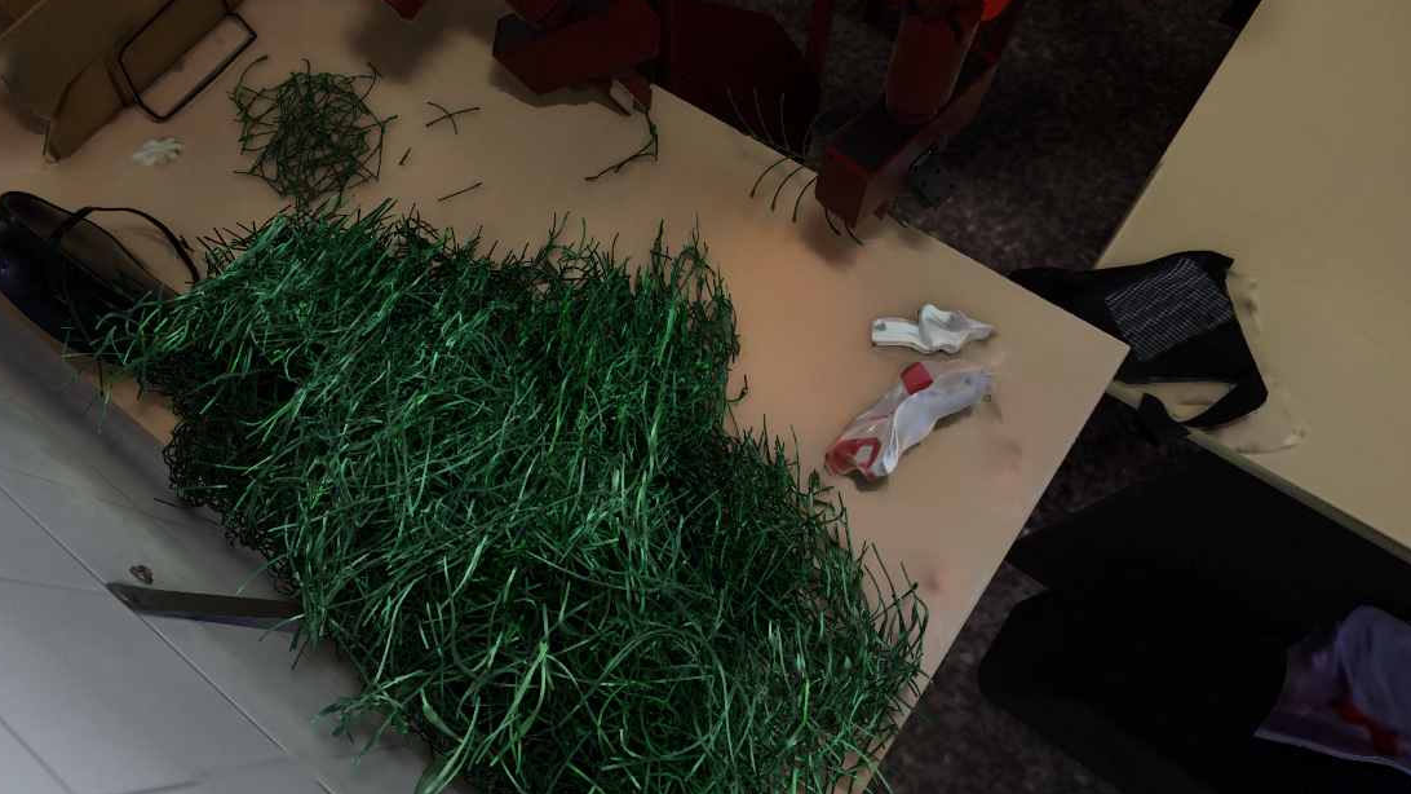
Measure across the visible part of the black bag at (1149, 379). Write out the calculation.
Physical size ≈ 17.6 cm
Endpoints: (1119, 266), (1166, 443)
Size in pixels = √((1166 − 1119)² + (443 − 266)²) = 183 px
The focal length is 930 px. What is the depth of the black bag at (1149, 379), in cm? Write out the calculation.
Distance from the camera = focal length × physical size ÷ size in pixels = 930 × 17.6 ÷ 183 = 89.4 cm
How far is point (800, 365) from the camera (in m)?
0.871
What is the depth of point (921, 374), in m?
0.840
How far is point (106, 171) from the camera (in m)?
1.040
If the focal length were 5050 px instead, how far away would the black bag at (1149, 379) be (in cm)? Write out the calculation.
Distance from the camera = focal length × physical size ÷ size in pixels = 5050 × 17.6 ÷ 183 = 485.7 cm
